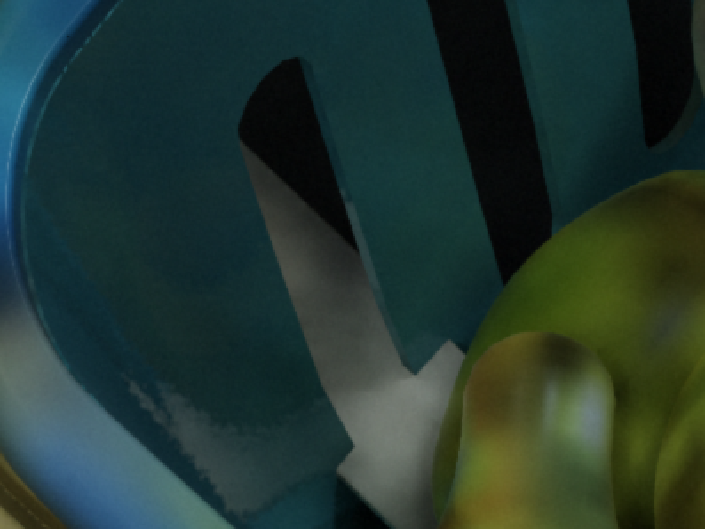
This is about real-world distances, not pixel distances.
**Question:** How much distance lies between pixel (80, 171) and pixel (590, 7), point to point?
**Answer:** 10 cm

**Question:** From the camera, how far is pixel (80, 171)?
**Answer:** 38 cm

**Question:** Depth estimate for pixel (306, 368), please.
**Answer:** 45 cm

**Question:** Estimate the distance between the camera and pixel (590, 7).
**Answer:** 46 cm

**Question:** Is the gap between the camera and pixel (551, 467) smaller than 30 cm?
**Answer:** No

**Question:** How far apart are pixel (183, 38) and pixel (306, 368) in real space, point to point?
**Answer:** 7 cm

